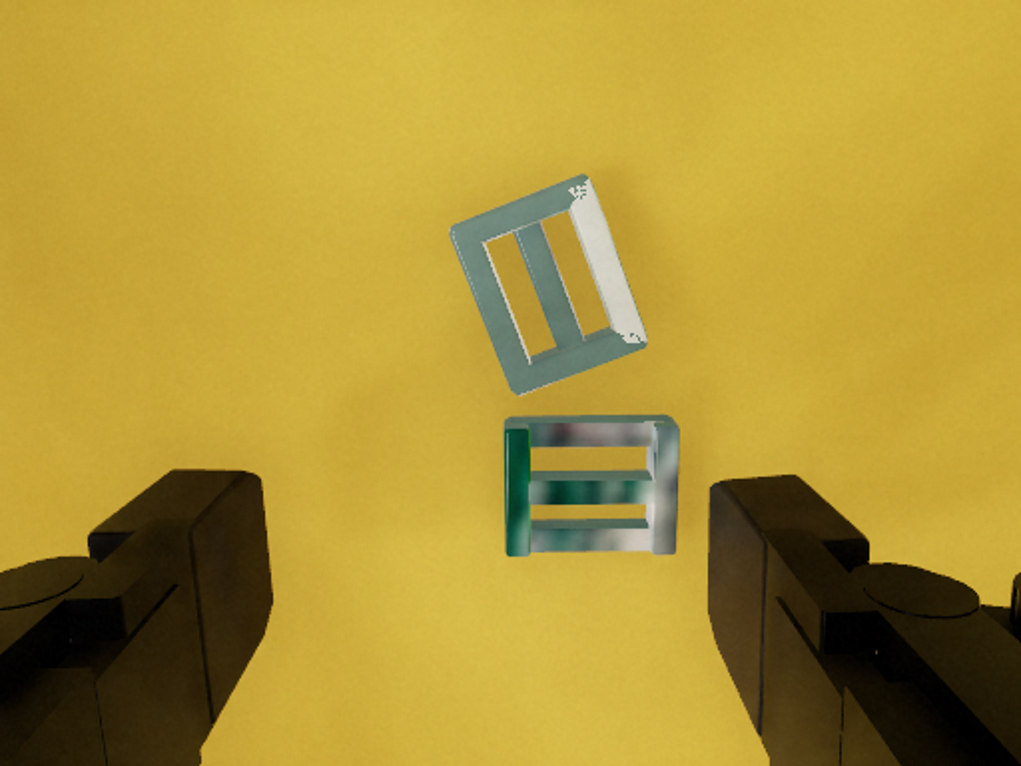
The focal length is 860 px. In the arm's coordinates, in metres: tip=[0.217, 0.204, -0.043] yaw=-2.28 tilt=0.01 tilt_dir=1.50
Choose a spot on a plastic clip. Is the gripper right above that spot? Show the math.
Plastic clip: pixel (663, 499)
Spot straight below the gripper: (491, 498)
Gap right in the image ≈ 0.020 m
Gap up in the image ≈ 0.001 m
Image right, in the arm's axes = (cos(yaw), sin(yaw)) = (cos(-2.28), sin(-2.28)) = (-0.651, -0.759)
Image up, in the arm's axes = (-sin(yaw), cos(yaw)) = (0.759, -0.651)
Move = gap right * image right + gap up * image up = 0.020 * (-0.651, -0.759) + 0.001 * (0.759, -0.651) = (-0.012, -0.016) m
Target = tip + move = (0.217, 0.204) + (-0.012, -0.016) = (0.205, 0.188) m
Length of the move = sqrt((-0.012)^2 + (-0.016)^2) = 0.02000 m
Lined up (within 0.02 m)? 0.02000 >= 0.02, so no
